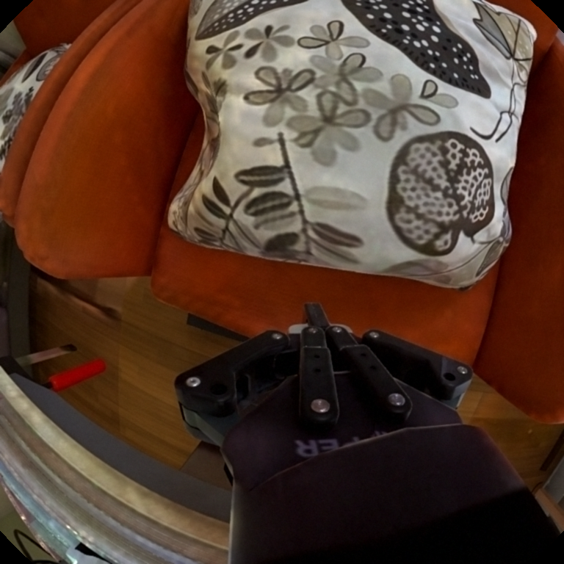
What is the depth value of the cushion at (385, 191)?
The z-distance from the camera to the cushion at (385, 191) is 0.176m.
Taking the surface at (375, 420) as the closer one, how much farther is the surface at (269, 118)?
The difference in camera distance, the surface at (269, 118) minus the surface at (375, 420), is 0.101m.
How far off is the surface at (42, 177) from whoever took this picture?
The distance between the lens and the surface at (42, 177) is 0.171m.
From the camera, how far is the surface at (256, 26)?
The surface at (256, 26) has a depth from the camera of 0.146m.
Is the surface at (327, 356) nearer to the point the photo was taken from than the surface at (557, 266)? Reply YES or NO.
YES
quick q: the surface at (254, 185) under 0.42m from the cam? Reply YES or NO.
YES
